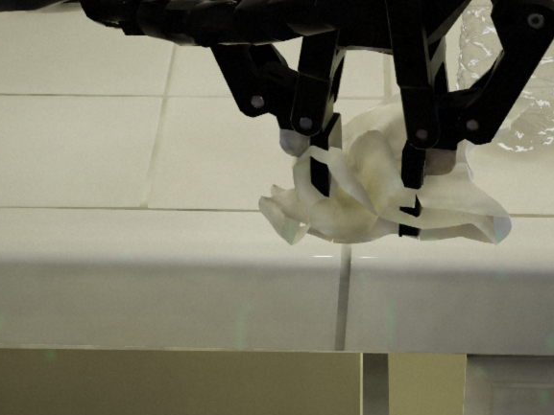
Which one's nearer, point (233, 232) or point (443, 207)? point (443, 207)
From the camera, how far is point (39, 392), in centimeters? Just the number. 106.5
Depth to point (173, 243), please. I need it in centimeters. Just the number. 85.1
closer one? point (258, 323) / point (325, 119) point (325, 119)
